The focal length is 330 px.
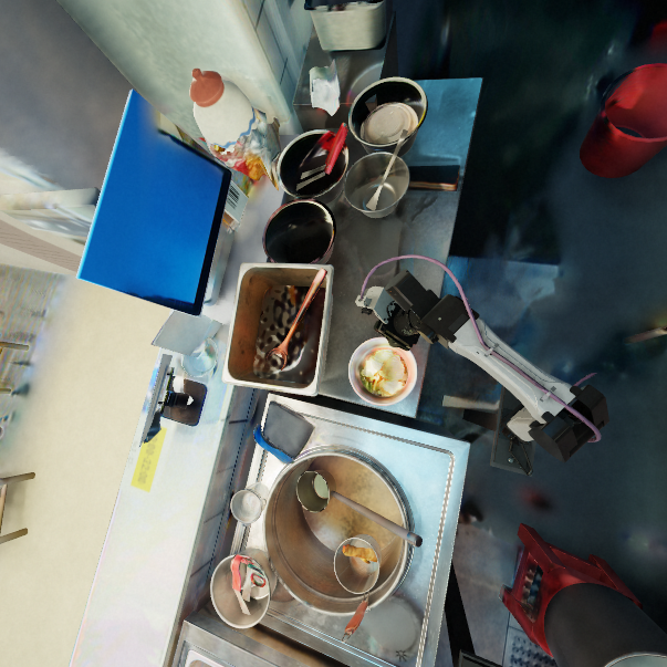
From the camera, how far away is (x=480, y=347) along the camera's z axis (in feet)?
1.697

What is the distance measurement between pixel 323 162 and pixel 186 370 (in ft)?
2.504

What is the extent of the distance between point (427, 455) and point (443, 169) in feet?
2.643

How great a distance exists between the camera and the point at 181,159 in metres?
0.721

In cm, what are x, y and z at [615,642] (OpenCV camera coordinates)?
(74.4, 81.6, 85.5)

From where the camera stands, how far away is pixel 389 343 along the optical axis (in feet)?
2.629

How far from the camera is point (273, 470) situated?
1.013m

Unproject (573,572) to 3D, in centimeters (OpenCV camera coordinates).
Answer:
(86.3, 86.2, 116.8)

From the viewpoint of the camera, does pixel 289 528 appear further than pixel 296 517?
No

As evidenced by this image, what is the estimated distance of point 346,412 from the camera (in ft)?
3.245

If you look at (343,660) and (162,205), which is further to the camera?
(343,660)

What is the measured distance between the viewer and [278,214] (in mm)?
930

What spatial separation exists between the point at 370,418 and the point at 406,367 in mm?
230

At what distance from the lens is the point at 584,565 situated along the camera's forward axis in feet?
4.262

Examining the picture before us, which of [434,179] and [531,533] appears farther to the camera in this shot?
[531,533]

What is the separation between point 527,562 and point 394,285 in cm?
145.3

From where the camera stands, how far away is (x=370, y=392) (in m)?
0.837
